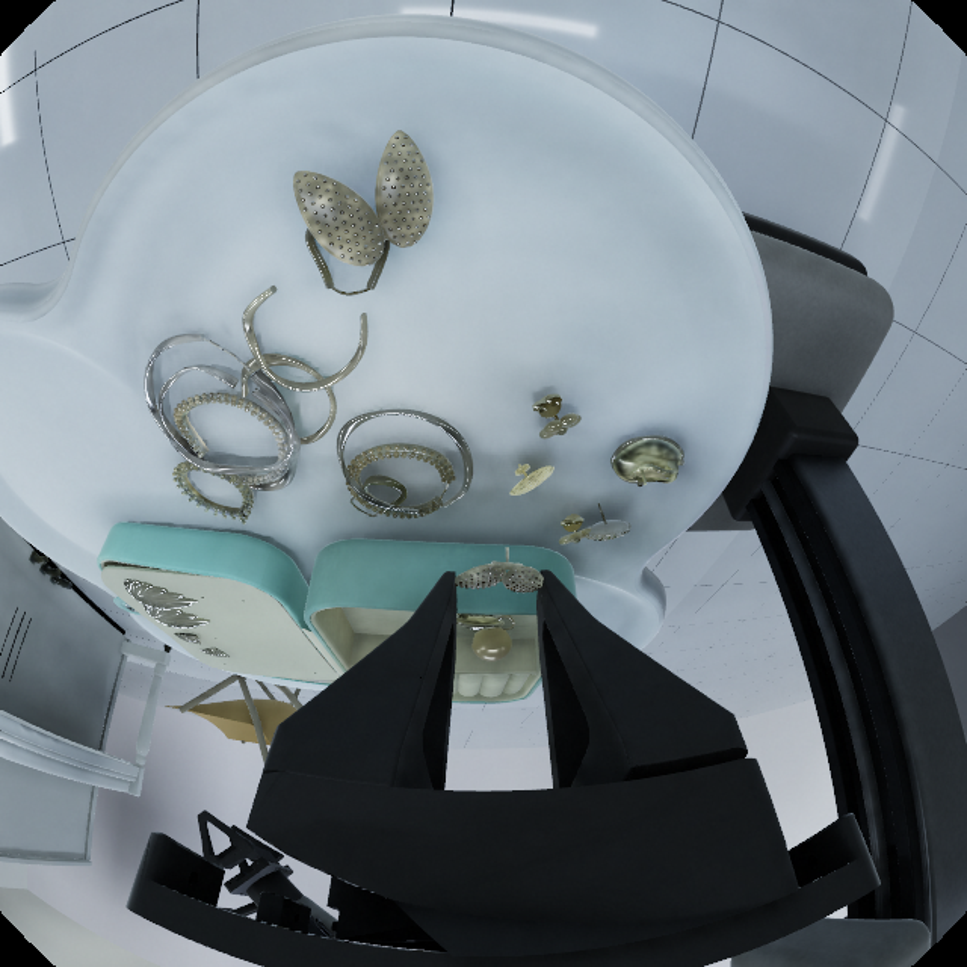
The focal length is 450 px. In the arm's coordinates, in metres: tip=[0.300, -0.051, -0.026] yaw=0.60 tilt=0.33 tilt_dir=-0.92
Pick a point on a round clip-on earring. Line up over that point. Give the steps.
Round clip-on earring: at (648, 463)
Where the gripper would land: (493, 501)
Offset right in the picture: about 0.046 m
Offset up in the picture: about 0.024 m
Picture right, in the arm's axes = (cos(yaw), sin(yaw)) = (cos(0.60), sin(0.60)) = (0.825, 0.565)
Picture up, in the arm's axes = (-sin(yaw), cos(yaw)) = (-0.565, 0.825)
Move = offset right * picture right + offset up * picture up = 0.046 * (0.825, 0.565) + 0.024 * (-0.565, 0.825) = (0.024, 0.046) m
Target = tip + move = (0.300, -0.051) + (0.024, 0.046) = (0.324, -0.005) m
Length of the move = sqrt(0.024^2 + 0.046^2) = 0.052 m
Lined up before the move (within 0.02 m)? 0.052 >= 0.02, so no
